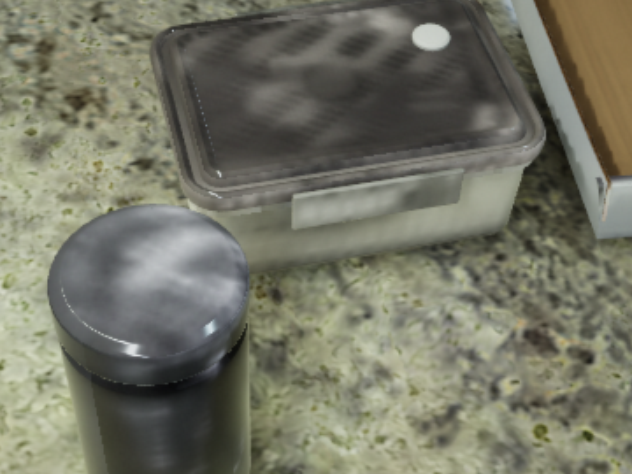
quick q: the food container seen at (x=292, y=97) under 900 millimetres from the cam?
Yep.
Could you estimate how far the black can seen at (x=132, y=318) is from the camera (millimetres)? Leave out the unit.
391
Checking: how far is pixel (x=359, y=120) from my camera right now (millimetres)? Leave out the unit.
543
Pixel (x=583, y=294): more than 410 millimetres from the lens or not?
Yep.
Give me the range from the camera to pixel (x=343, y=285). In millimetres, please. Leave out the unit.
570
From this vantage point, how far off is pixel (x=617, y=179) (millimetres)? Leave out the unit.
568
